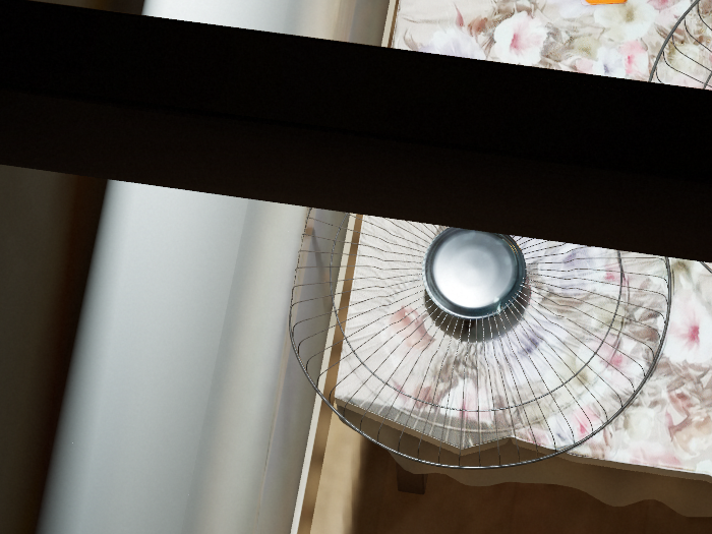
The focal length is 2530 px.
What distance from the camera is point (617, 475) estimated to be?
330.0 cm

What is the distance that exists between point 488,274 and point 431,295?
3.10 inches

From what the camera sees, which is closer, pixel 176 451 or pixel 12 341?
pixel 12 341

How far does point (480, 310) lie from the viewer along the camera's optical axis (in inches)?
128.46

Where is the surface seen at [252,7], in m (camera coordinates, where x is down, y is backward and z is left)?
(-0.267, -2.606, 0.106)

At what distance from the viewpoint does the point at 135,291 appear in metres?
2.160

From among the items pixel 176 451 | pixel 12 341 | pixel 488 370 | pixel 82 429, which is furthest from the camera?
pixel 488 370

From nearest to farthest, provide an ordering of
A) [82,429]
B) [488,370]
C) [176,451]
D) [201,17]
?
[82,429] < [201,17] < [176,451] < [488,370]

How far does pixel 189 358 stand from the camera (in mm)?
2532

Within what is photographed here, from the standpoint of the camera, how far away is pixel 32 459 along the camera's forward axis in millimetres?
1830

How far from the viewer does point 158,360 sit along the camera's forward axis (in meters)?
2.336

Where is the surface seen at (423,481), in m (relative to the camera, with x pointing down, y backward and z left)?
(0.340, -4.010, -0.107)

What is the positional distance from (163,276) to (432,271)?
102.6cm

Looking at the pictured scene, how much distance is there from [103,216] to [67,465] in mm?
196

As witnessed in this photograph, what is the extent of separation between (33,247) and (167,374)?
27.04 inches

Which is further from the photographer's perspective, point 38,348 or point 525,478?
point 525,478

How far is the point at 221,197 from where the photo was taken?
2.584 metres

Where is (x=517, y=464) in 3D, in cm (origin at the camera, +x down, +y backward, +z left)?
(25.3, -324.9, -20.7)

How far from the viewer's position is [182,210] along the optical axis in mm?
2347

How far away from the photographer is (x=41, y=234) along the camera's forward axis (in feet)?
5.732

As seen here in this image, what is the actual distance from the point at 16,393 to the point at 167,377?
0.663 m

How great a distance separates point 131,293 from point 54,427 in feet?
0.879

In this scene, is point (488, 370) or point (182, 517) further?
point (488, 370)
